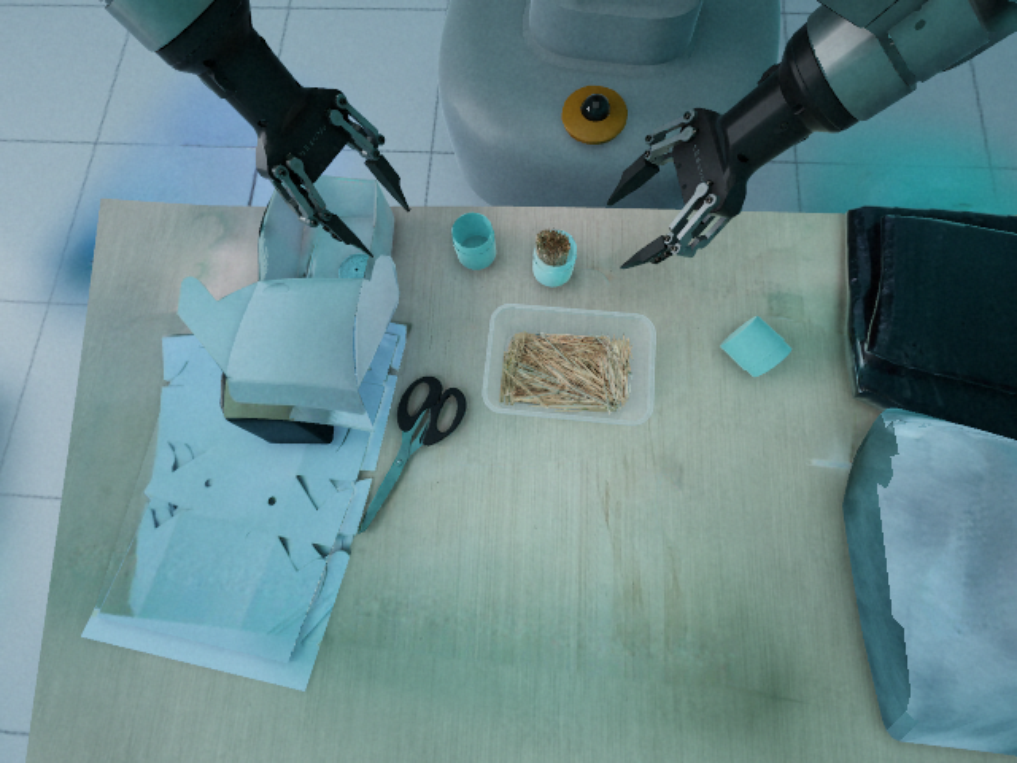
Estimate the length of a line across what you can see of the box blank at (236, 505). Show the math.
True size ≈ 24.1 cm
Edges: (149, 481), (336, 534)
Apparent size = √((336 − 149)² + (534 − 481)²) = 194 px
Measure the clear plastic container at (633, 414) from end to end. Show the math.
True size ≈ 17.9 cm
Edges: (486, 356), (654, 371)
Apparent size = √((654 − 486)² + (371 − 356)²) = 169 px
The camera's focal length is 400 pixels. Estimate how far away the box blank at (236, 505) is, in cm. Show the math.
Distance from the camera = focal length × true size ÷ apparent size = 400 × 24.1 ÷ 194 = 49.7 cm
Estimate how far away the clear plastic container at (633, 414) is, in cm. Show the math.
Distance from the camera = focal length × true size ÷ apparent size = 400 × 17.9 ÷ 169 = 42.4 cm
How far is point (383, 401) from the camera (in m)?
0.495
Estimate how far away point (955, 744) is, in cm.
40.0
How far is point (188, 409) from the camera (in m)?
0.498
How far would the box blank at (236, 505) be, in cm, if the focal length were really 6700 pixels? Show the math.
Distance from the camera = focal length × true size ÷ apparent size = 6700 × 24.1 ÷ 194 = 832.3 cm
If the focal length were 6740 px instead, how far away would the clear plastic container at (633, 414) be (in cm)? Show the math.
Distance from the camera = focal length × true size ÷ apparent size = 6740 × 17.9 ÷ 169 = 713.9 cm
